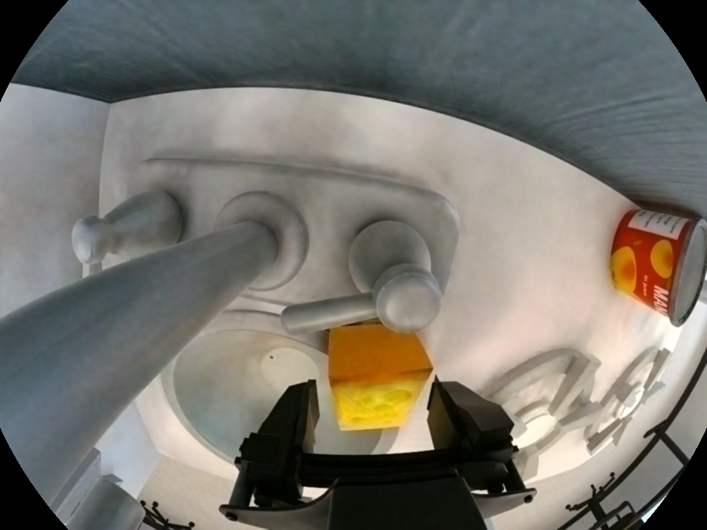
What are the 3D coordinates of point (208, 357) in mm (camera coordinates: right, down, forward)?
(-105, 68, 168)

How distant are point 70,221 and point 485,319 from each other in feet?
0.764

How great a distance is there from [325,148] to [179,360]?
0.149 m

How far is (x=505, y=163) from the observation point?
4.10 inches

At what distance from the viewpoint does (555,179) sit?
0.344 ft

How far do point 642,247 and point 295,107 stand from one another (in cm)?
19.8

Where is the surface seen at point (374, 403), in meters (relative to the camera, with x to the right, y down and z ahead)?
(0.010, 0.064, 0.112)

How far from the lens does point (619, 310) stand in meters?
0.126

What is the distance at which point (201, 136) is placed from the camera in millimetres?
101

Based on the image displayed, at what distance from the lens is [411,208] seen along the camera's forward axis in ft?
0.319

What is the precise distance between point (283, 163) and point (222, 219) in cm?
3.3

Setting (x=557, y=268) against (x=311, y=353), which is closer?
(x=557, y=268)

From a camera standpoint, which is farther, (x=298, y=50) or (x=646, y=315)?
(x=646, y=315)

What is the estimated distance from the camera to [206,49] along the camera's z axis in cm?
5.9

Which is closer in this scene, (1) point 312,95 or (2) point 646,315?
(1) point 312,95

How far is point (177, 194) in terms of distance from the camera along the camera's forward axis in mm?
95

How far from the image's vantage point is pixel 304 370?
201 mm
